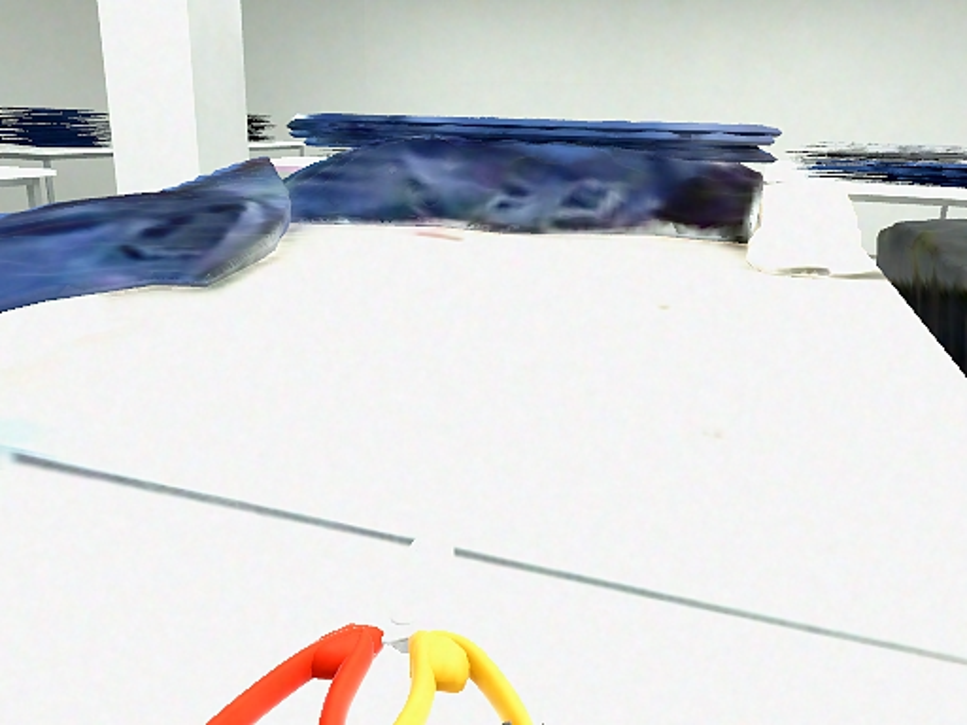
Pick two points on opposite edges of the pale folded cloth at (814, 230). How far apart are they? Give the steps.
Physical size ≈ 15.3 cm
Endpoints: (759, 227), (861, 234)
Size in pixels = √((861 - 759)² + (234 - 227)²) = 102 px
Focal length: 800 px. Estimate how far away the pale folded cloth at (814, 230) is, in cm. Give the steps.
Depth = focal length · physical size / size in pixels = 800 · 15.3 / 102 = 120.0 cm
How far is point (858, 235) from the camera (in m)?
1.22
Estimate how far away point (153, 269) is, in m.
0.88
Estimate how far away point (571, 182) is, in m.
1.39
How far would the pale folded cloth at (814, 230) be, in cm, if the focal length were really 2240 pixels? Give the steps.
Depth = focal length · physical size / size in pixels = 2240 · 15.3 / 102 = 336.0 cm
